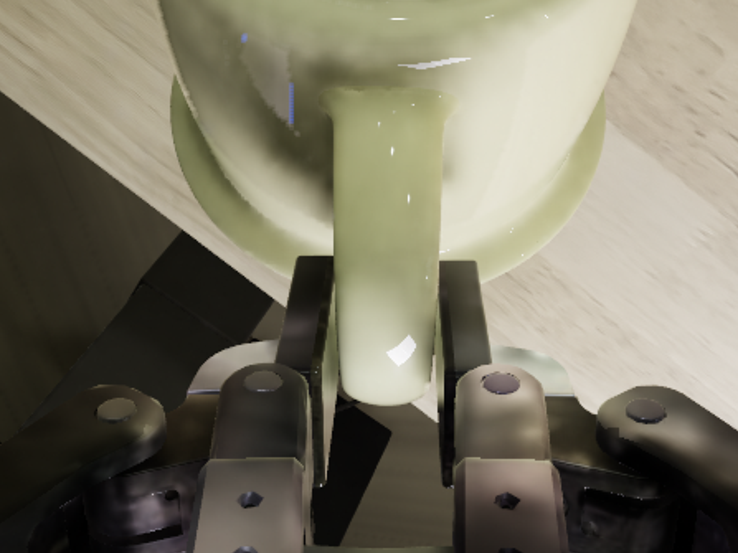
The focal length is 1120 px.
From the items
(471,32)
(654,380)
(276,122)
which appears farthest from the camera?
(654,380)

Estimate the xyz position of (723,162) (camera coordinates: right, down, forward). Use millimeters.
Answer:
(98, -31, 304)

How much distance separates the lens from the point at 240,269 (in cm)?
39.4

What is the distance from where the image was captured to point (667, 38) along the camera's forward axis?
28.9cm

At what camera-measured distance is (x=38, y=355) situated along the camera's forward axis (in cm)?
163.0

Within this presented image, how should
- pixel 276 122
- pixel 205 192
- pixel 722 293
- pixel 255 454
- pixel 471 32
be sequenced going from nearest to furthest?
pixel 255 454 → pixel 471 32 → pixel 276 122 → pixel 205 192 → pixel 722 293

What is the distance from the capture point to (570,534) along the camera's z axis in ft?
0.489

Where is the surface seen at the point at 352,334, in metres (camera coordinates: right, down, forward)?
(-0.002, 0.009, 0.170)

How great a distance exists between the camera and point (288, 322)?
0.555ft

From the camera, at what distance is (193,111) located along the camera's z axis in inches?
8.20

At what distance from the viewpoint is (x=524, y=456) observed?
0.135 metres

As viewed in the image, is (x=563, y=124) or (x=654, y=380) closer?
(x=563, y=124)

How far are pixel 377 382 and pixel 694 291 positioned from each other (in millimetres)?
182

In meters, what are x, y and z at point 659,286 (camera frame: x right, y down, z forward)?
(0.088, 0.003, 0.335)

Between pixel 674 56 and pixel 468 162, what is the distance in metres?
0.129

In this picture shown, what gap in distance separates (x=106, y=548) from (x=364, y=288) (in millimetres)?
50

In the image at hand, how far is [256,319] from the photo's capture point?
77.9 centimetres

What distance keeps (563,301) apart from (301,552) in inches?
9.66

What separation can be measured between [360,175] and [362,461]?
125.8 cm

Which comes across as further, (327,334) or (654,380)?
(654,380)

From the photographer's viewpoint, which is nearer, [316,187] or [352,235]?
[352,235]

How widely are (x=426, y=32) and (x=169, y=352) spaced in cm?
59.6

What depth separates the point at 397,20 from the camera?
15.6 centimetres
